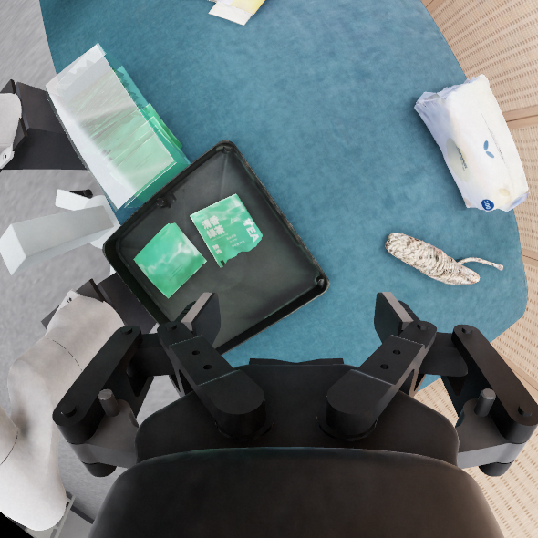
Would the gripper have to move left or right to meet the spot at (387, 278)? right
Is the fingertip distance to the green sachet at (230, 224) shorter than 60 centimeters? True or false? true
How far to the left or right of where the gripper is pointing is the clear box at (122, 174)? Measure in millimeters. left: 221
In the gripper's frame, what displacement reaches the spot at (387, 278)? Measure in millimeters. right: 158 / down: 95 / forward: 309
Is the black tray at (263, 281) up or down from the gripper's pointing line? down
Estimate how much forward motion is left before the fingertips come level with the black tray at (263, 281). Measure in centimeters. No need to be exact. 29
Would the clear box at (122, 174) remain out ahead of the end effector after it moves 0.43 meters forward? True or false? false
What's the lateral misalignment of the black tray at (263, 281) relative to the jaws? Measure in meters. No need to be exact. left: 0.05
